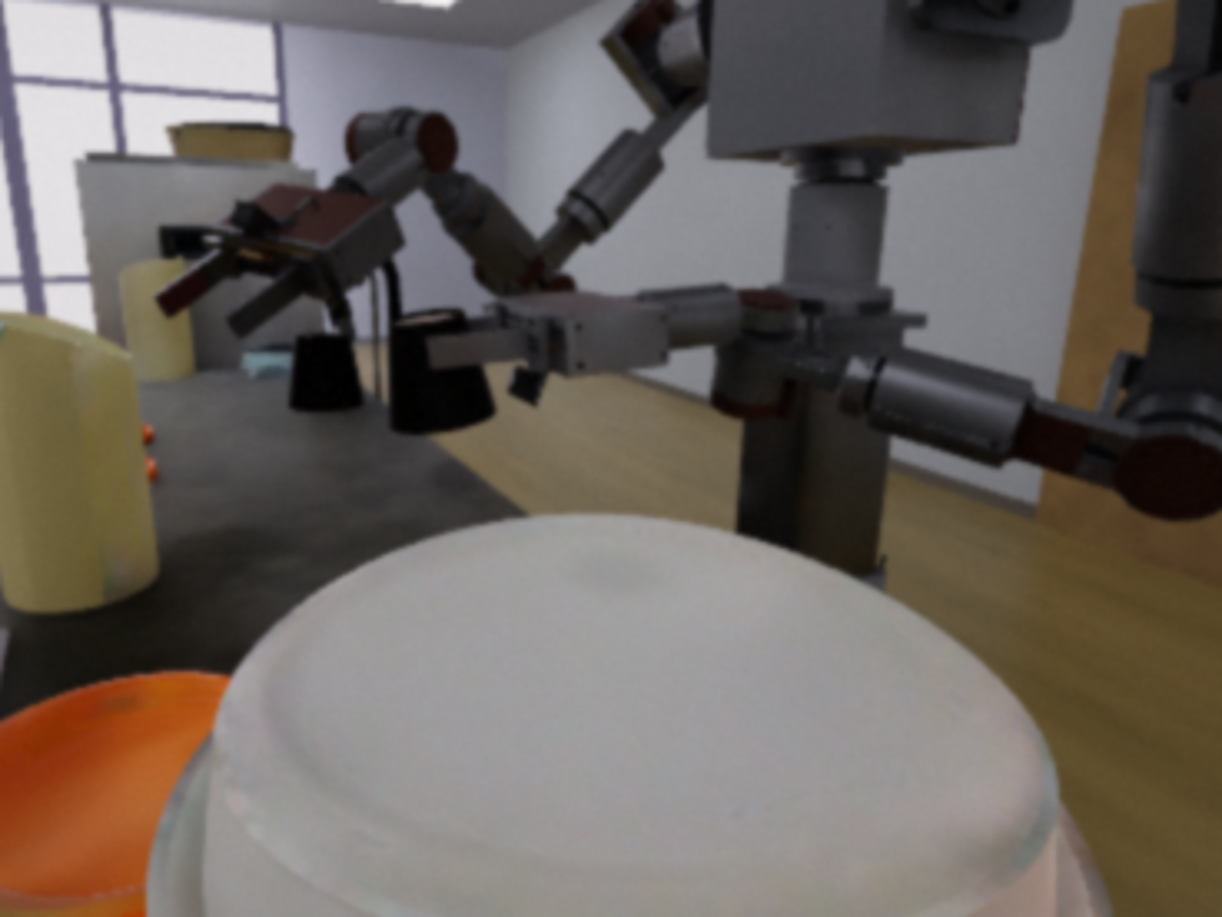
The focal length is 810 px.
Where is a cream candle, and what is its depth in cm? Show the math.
Pixel: (81, 506)
Opposite edges: (40, 316), (90, 607)
Size in pixels = sqrt((90 - 40)**2 + (607 - 316)**2) = 295 px
True size ~ 15.6 cm
Depth = focal length * true size / size in pixels = 810 * 15.6 / 295 = 42.8 cm
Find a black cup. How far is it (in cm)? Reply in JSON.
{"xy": [453, 393], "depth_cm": 57.5}
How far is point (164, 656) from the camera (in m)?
0.367
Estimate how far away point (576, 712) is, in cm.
7.5
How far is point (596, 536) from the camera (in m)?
0.116
